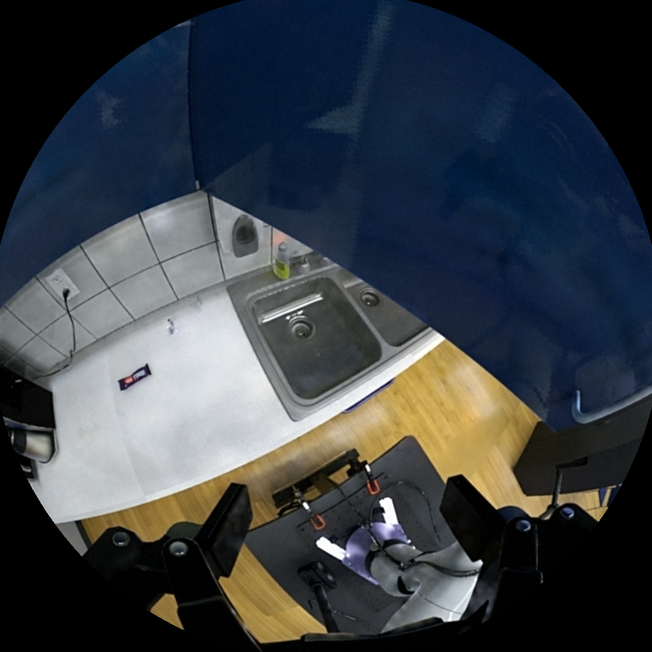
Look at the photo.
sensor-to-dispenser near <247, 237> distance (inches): 24
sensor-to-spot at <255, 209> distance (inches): 7
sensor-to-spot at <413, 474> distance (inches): 23
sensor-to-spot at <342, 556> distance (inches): 16
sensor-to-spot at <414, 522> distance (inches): 19
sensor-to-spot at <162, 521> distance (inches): 34
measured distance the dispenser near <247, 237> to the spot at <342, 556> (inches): 37
